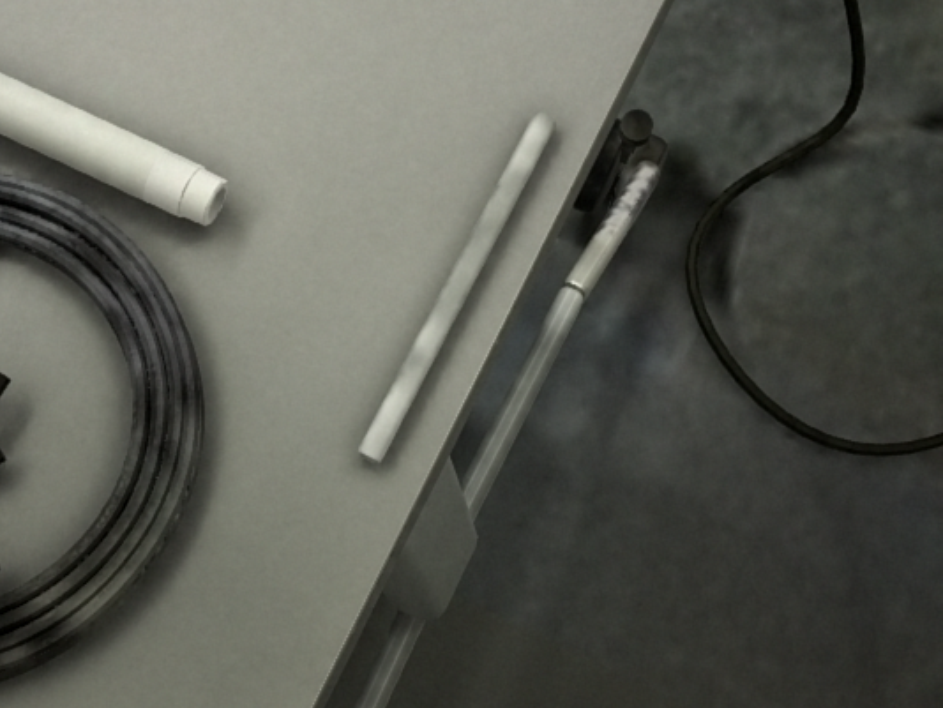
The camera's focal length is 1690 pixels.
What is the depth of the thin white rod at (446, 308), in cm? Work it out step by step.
Actual span ~ 12.6 cm
Endpoints: (367, 460), (548, 114)
Span in the image = sqrt((548 - 367)**2 + (460 - 114)**2) = 390 px
Depth = focal length * actual span / span in the image = 1690 * 12.6 / 390 = 54.6 cm
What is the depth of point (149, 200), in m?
0.531
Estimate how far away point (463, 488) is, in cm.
109.8
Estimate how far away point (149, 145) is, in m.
0.530
